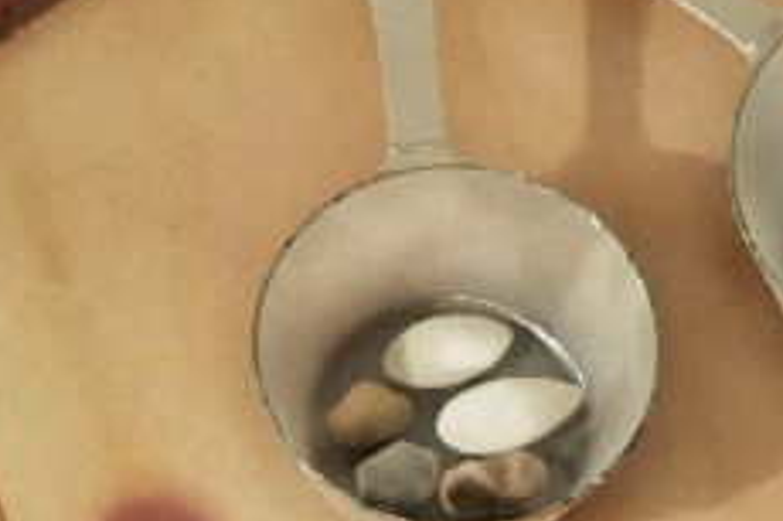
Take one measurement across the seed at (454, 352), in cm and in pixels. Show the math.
Real size ≈ 1.8 cm
Edge pixels: (384, 352), (503, 352)
Apparent size = 503 − 384 = 119 px
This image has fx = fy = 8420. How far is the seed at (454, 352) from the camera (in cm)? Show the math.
Distance from the camera = focal length × real size ÷ apparent size = 8420 × 1.8 ÷ 119 = 127.4 cm
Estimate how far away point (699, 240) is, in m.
1.317
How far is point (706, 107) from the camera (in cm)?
132.8
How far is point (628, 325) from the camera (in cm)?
128.4
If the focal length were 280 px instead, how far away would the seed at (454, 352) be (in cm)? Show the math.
Distance from the camera = focal length × real size ÷ apparent size = 280 × 1.8 ÷ 119 = 4.2 cm
